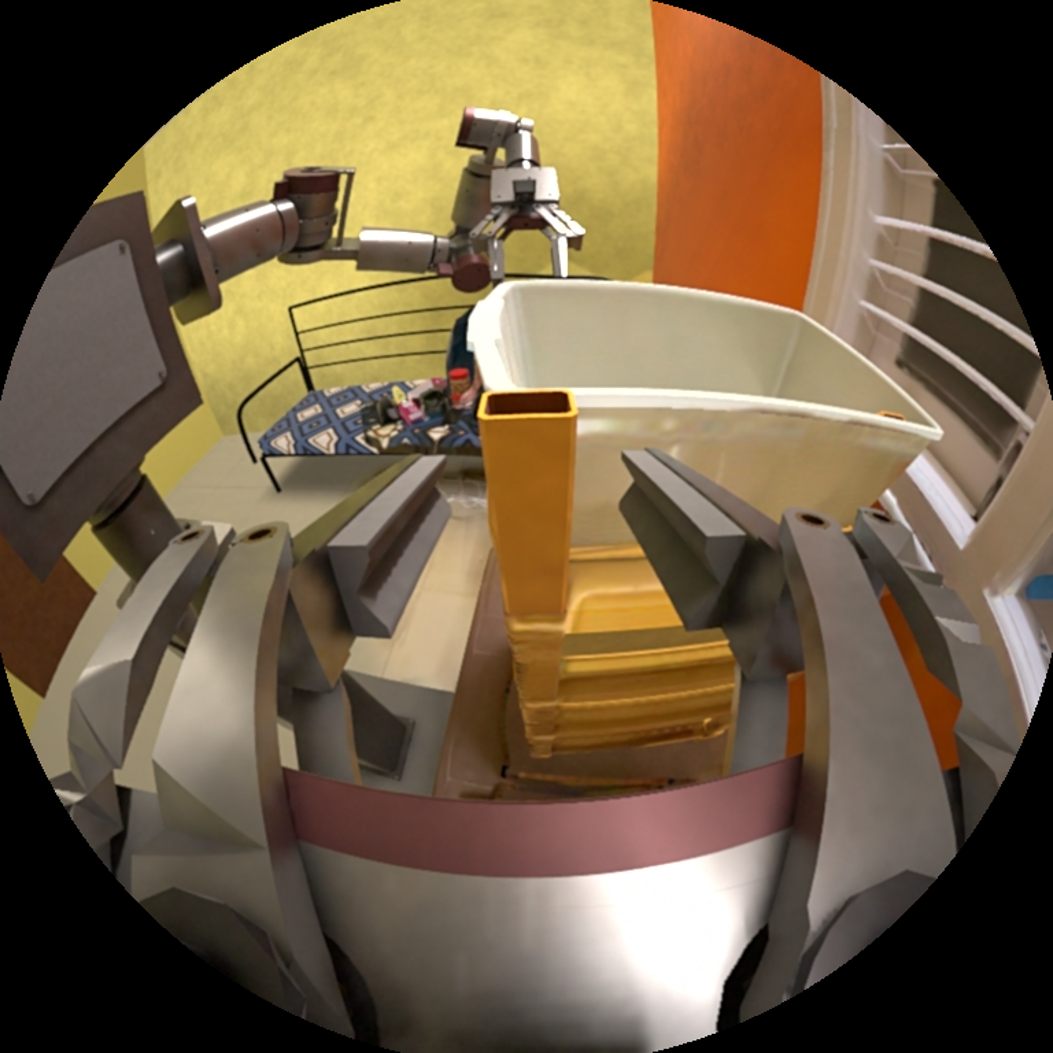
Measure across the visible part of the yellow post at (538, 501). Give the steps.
Actual size ≈ 3.3 cm
Opposite edges: (489, 501), (572, 501)
Size in pixels = 572 − 489 = 83 px
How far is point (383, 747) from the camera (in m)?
0.78
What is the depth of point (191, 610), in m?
0.31
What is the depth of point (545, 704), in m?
0.32
